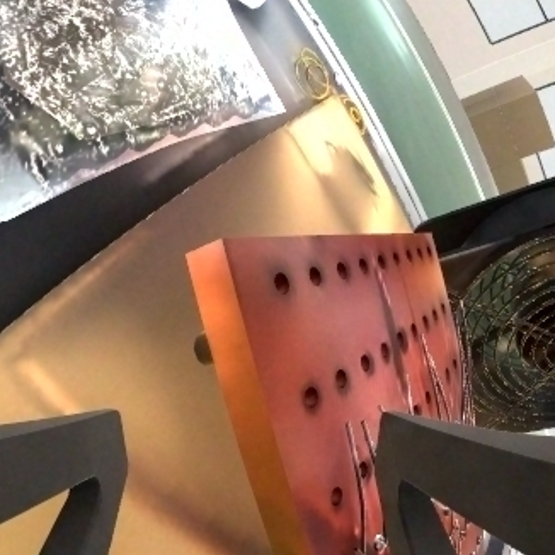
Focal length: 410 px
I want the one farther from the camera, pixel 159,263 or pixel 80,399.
pixel 159,263
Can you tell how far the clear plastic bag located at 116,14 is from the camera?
around 11.2 centimeters
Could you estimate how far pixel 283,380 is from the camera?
around 9.5 centimeters
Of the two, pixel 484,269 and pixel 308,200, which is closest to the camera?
pixel 308,200
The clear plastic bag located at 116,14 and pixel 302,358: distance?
around 12.5 centimeters
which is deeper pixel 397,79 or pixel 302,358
pixel 397,79
